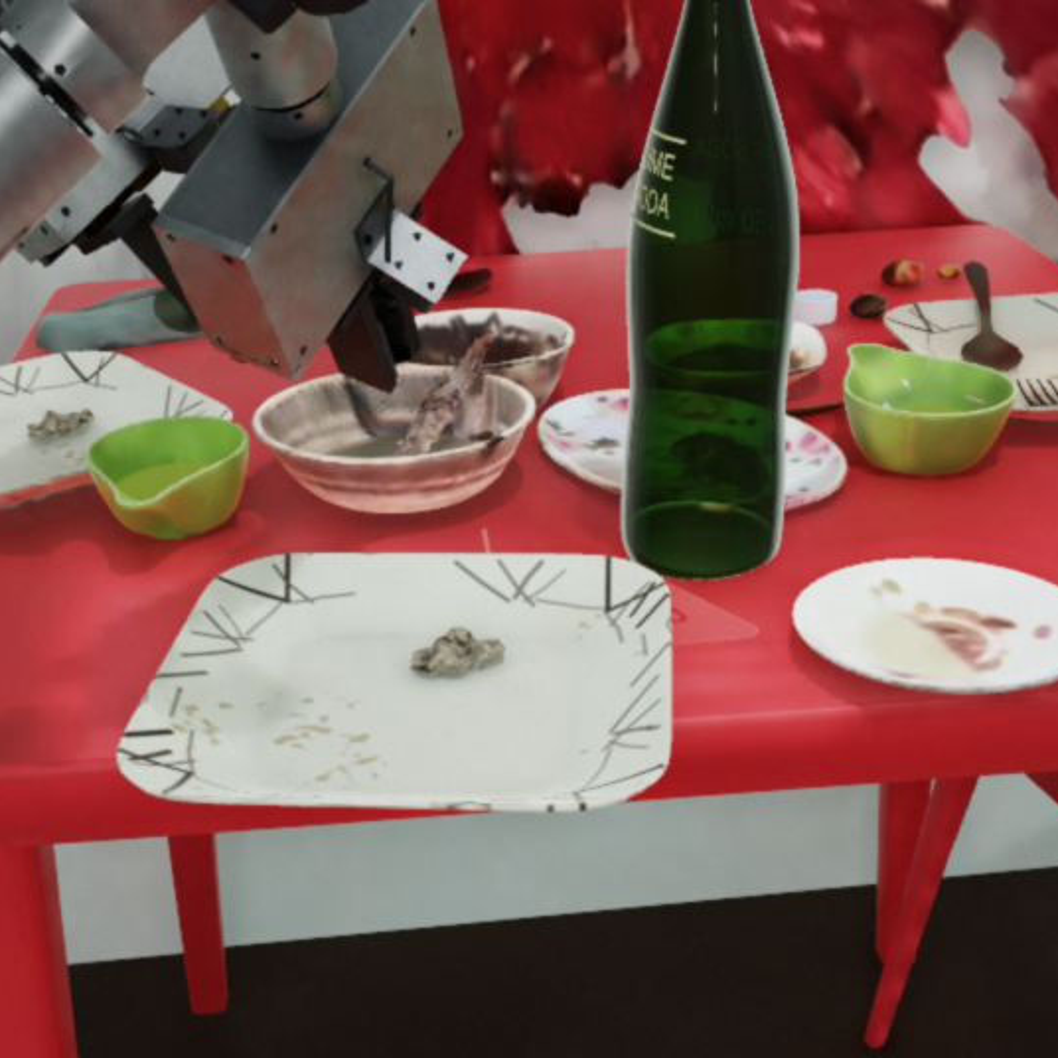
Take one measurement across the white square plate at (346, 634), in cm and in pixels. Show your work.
Actual span ≈ 21.0 cm
Opposite edges: (151, 681), (671, 681)
Span in the image = 671 - 151 = 520 px
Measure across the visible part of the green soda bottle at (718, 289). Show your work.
Actual span ≈ 7.5 cm
Opposite edges: (627, 286), (797, 293)
Span in the image = √((797 - 627)² + (293 - 286)²) = 170 px
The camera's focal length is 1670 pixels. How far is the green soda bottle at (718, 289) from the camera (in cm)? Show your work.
Depth = focal length × actual span / span in the image = 1670 × 7.5 / 170 = 73.7 cm
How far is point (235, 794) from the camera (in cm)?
61.2
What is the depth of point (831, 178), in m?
1.36
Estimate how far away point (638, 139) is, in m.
1.33
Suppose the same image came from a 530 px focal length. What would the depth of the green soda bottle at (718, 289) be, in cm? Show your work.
Depth = focal length × actual span / span in the image = 530 × 7.5 / 170 = 23.4 cm
